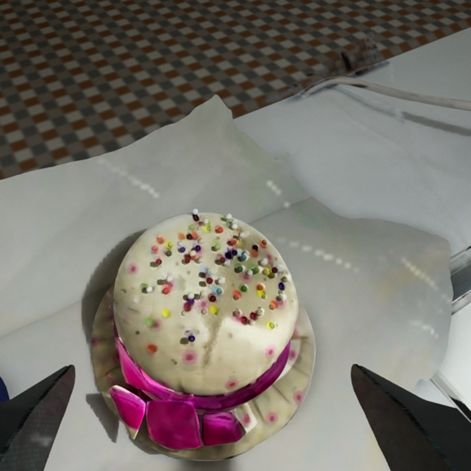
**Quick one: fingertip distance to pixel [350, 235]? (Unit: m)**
Approx. 0.196 metres.

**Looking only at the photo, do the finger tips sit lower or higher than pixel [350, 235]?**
Lower.

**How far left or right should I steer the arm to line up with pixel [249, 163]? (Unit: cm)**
Right 3.4 centimetres.

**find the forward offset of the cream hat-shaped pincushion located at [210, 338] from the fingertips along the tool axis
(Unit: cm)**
Approx. 3.5 centimetres.

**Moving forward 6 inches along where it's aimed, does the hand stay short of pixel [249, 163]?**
Yes.

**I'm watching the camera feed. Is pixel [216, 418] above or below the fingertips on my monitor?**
Below.

